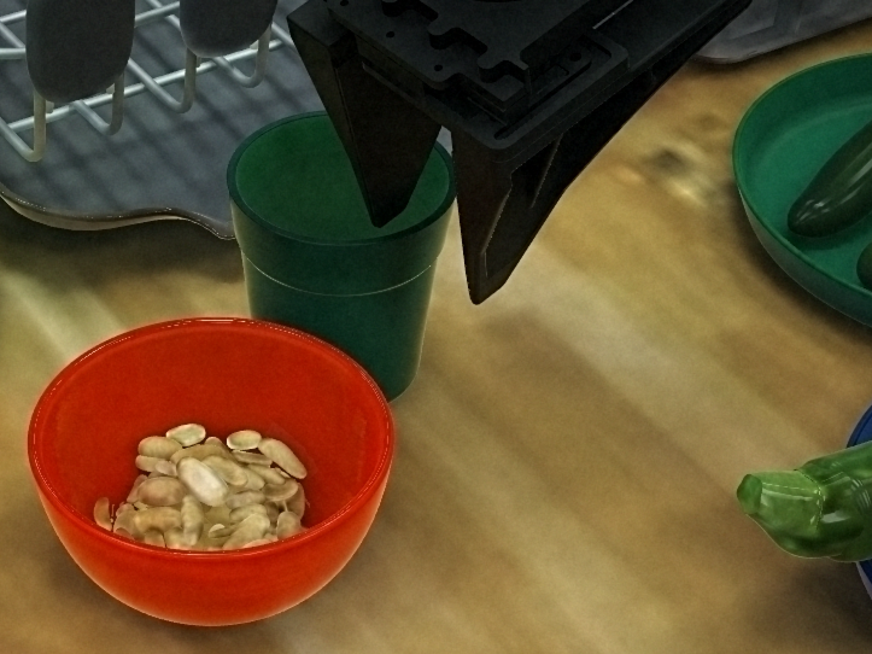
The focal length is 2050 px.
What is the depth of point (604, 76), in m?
0.561
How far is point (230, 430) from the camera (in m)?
0.674
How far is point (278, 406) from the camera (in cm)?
66.9
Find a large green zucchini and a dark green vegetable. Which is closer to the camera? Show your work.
Large green zucchini: at (786, 507), depth ≈ 59.6 cm
Dark green vegetable: at (842, 190), depth ≈ 76.8 cm
Depths: 59.6 < 76.8
Closer: large green zucchini
